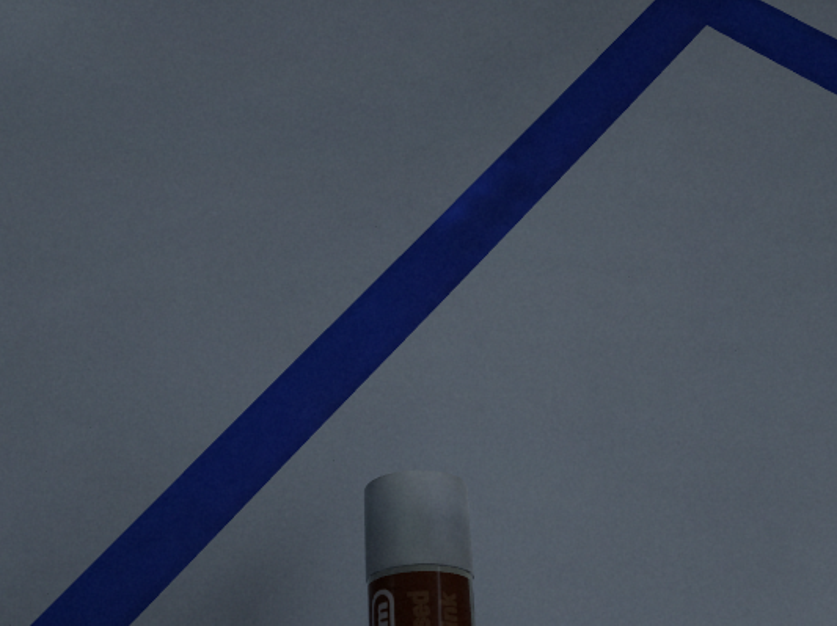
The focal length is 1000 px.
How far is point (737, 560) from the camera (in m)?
0.298
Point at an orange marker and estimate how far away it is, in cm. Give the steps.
Location: (434, 510)
Opposite edges: (364, 550), (472, 547)
Size in the image = √((472 - 364)² + (550 - 547)²) = 108 px
Actual size ≈ 1.8 cm
Depth = focal length · actual size / size in the image = 1000 · 1.8 / 108 = 16.7 cm
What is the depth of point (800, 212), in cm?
35.1
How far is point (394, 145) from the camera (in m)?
0.383
